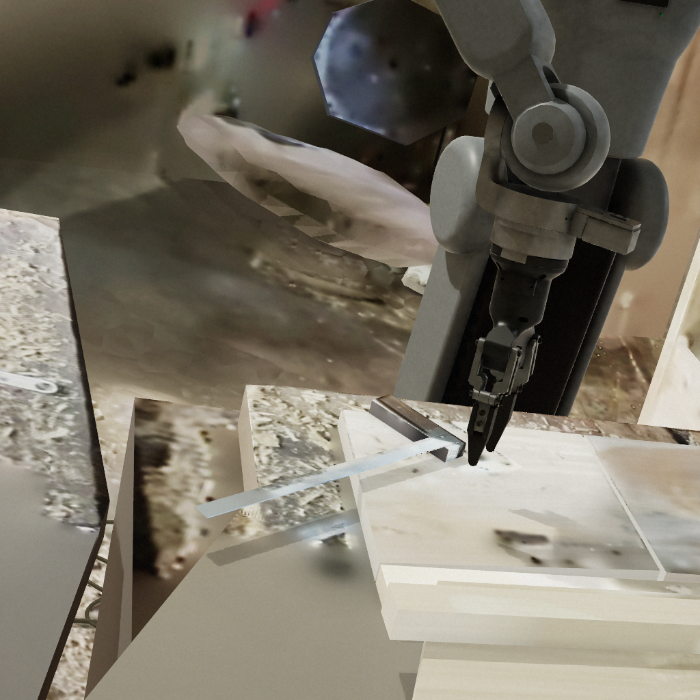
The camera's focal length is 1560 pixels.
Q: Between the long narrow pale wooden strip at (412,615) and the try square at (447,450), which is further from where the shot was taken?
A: The try square
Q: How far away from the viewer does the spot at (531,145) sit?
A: 133 centimeters
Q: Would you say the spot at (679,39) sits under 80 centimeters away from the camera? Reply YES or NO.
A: NO
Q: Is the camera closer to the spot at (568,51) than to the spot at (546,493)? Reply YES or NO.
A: NO
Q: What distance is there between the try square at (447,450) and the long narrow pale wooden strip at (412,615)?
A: 33 centimeters
